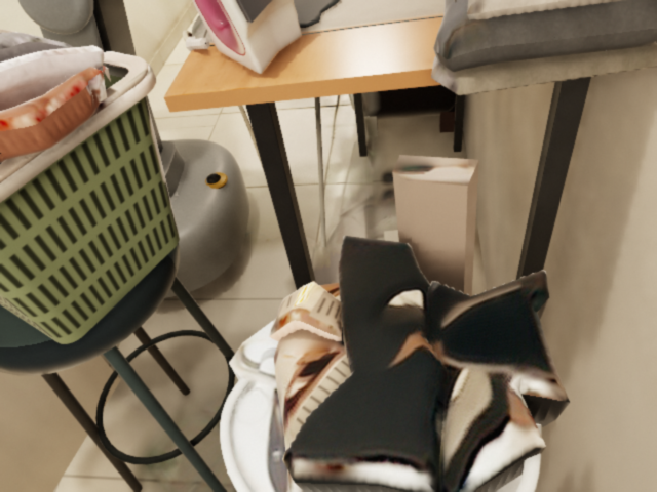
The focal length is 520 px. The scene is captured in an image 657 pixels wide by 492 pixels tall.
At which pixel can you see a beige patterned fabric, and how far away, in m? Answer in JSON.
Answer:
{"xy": [319, 315], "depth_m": 0.483}

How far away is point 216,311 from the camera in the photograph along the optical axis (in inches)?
59.89

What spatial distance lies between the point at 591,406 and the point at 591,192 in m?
0.25

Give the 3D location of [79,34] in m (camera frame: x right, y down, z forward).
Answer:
(-0.535, -0.455, 1.111)

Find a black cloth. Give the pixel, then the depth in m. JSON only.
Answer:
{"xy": [363, 434], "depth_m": 0.396}

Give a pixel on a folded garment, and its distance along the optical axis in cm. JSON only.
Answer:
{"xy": [537, 32], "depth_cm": 40.9}

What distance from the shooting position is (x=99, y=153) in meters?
0.56

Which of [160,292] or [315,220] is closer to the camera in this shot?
[160,292]

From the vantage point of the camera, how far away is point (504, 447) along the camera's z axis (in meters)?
0.37

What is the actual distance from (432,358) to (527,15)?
28.4cm

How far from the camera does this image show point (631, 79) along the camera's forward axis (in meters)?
0.48

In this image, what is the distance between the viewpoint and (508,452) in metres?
0.37

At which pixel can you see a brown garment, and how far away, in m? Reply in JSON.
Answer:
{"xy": [54, 112], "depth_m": 0.460}

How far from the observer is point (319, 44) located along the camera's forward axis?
56.8 centimetres

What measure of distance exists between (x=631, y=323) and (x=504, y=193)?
687 mm

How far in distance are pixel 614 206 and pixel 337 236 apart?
117.5 centimetres

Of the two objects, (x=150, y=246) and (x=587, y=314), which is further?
(x=150, y=246)

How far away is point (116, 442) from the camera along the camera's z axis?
1.27 meters

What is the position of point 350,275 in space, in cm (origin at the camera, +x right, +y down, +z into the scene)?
(2.2, 2.9, 51.4)

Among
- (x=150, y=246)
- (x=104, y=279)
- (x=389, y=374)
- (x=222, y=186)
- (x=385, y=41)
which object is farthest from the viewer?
(x=222, y=186)

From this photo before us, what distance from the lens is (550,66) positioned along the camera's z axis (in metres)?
0.43
